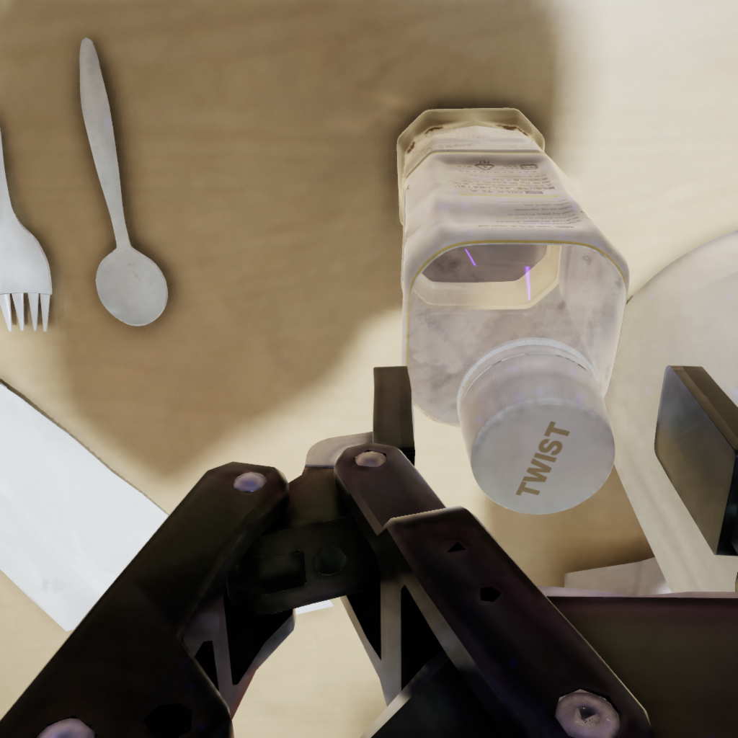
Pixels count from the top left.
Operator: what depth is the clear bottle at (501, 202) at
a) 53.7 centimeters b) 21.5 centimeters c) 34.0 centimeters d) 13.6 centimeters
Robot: b)
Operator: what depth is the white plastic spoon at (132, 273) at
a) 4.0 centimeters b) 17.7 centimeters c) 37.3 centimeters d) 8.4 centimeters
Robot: c)
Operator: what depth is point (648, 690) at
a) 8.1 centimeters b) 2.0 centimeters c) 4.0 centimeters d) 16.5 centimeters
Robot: a)
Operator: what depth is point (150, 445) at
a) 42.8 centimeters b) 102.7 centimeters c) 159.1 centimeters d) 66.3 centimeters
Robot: a)
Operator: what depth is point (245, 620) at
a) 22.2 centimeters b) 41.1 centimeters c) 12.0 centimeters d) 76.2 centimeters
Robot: c)
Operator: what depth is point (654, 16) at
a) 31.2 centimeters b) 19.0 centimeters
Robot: a)
